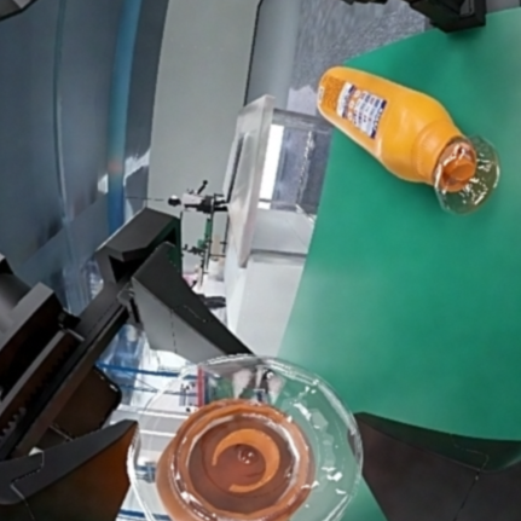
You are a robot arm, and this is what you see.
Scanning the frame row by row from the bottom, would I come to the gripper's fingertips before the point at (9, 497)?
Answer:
No
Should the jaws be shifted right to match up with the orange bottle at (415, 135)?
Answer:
Yes
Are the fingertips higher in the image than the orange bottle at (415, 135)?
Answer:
No
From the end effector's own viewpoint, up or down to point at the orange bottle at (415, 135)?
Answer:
up
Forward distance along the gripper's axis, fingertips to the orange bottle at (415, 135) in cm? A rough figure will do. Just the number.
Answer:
9
